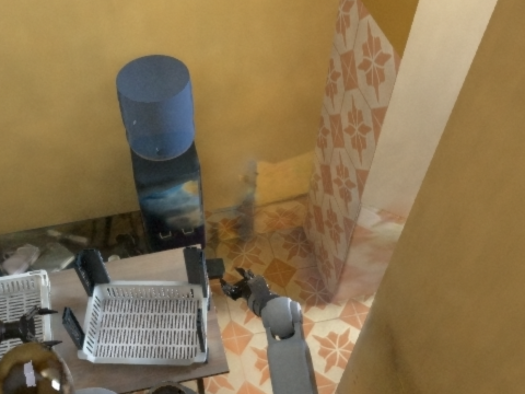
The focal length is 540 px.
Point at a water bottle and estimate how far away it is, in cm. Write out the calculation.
Location: (152, 134)
Opposite edges: (148, 55), (167, 159)
Size in pixels = √((167 − 148)² + (159 − 55)²) = 106 px
True size ≈ 38.3 cm
Distance from the camera = focal length × true size / size in pixels = 540 × 38.3 / 106 = 195.1 cm
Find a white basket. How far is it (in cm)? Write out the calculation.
Location: (137, 361)
Opposite edges: (142, 281), (142, 365)
Size in pixels = 365 − 281 = 84 px
True size ≈ 29.0 cm
Distance from the camera = focal length × true size / size in pixels = 540 × 29.0 / 84 = 186.4 cm
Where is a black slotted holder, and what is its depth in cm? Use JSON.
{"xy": [197, 277], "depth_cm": 184.9}
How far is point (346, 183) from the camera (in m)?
2.193
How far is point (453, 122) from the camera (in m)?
1.009
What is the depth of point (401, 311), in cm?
138.6
